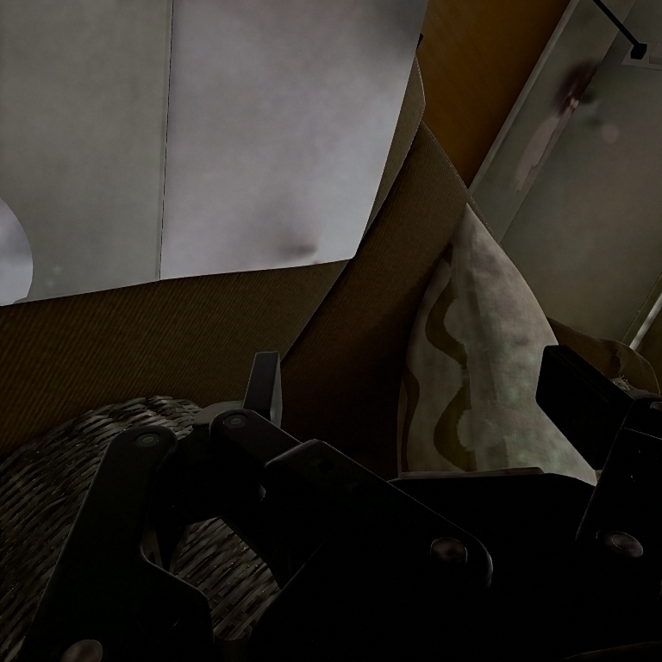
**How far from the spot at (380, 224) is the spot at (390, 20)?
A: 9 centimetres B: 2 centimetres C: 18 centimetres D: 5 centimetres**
C: 18 centimetres

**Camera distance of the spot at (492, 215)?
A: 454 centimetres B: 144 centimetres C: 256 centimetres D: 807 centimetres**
B: 144 centimetres

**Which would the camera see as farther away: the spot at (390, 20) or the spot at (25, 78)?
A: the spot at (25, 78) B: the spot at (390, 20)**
B: the spot at (390, 20)

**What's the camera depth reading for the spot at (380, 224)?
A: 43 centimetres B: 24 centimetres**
A: 43 centimetres

